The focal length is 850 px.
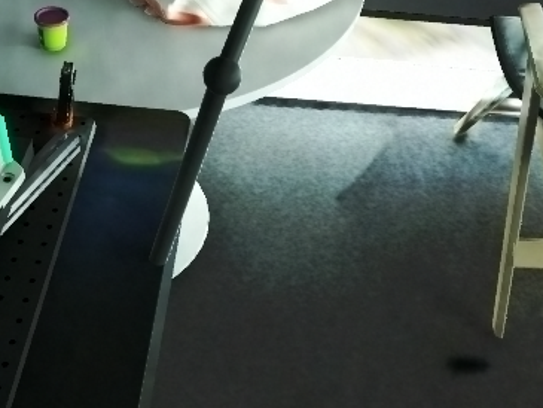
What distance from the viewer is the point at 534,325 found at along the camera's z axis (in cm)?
196.0

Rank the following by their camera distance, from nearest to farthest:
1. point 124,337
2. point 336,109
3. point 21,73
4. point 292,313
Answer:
point 124,337, point 21,73, point 292,313, point 336,109

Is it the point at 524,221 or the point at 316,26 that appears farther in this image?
the point at 524,221

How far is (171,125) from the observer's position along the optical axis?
1.100 metres

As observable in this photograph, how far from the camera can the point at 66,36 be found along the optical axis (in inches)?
51.66

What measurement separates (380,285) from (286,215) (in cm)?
29.8

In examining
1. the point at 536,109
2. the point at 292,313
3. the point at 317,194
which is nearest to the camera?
the point at 536,109

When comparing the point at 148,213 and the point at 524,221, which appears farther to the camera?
the point at 524,221

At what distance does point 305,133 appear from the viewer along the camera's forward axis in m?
2.355

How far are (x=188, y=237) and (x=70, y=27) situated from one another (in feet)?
2.575

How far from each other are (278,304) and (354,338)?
185 millimetres

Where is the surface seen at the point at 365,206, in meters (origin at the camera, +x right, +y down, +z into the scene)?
(0.239, 0.005, 2.176)

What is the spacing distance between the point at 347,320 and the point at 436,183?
1.773ft

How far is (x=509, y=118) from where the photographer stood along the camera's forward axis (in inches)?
98.31

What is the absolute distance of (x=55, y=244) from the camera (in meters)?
0.923

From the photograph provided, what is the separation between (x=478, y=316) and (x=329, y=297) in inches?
13.48

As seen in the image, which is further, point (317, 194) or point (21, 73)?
point (317, 194)

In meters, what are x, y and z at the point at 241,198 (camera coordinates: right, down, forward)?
(-0.075, -0.013, 2.150)

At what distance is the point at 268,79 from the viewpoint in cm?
129.1

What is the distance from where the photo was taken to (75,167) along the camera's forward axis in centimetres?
101.0

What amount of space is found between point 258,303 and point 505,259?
0.555 meters

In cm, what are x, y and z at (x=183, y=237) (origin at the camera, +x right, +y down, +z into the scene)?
(-20.7, 7.8, 201.7)

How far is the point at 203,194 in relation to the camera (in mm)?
2127
